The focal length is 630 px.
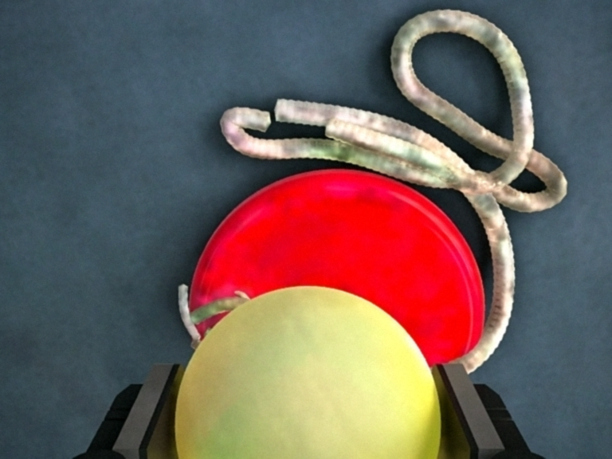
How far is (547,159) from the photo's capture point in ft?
0.663

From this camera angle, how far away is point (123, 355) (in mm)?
231

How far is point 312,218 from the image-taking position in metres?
0.196

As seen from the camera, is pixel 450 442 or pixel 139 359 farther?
pixel 139 359

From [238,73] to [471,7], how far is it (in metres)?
0.075

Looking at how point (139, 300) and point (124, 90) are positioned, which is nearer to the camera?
point (124, 90)

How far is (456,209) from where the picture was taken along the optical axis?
213 mm

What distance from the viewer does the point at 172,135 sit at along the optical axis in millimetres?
206

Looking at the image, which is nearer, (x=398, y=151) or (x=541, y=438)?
(x=398, y=151)

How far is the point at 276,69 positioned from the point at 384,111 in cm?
3.7

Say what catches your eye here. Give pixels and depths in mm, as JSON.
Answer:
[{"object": "red round toy", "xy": [429, 292], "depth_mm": 202}]

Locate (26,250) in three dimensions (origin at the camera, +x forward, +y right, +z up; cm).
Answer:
(21.9, -9.7, -0.7)

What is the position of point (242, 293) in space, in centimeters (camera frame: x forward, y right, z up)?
(20.3, -2.0, -2.1)

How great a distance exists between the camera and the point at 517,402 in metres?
0.235

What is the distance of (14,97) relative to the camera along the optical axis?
8.00 inches

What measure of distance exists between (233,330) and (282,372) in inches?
0.71

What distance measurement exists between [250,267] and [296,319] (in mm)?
66

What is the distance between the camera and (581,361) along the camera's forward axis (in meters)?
0.230
